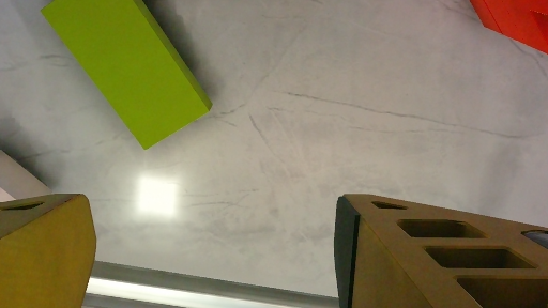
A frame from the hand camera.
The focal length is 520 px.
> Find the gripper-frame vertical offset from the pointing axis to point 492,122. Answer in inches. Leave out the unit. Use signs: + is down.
1.2
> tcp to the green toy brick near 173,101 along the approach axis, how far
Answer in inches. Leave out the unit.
4.0
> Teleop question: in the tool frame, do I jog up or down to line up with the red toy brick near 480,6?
up
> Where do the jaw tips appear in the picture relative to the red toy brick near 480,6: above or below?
Below
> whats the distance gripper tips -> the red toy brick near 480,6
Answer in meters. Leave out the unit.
0.137
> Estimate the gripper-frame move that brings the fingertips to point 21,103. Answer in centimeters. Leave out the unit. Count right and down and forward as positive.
(-9.4, 2.4, 11.7)
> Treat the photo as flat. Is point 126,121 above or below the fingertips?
Above
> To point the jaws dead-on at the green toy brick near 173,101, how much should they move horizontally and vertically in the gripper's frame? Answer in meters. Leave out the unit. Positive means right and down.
(-0.027, 0.017)
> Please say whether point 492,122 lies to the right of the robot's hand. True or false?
True
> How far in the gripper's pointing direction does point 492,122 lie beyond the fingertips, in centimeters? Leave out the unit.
10.9
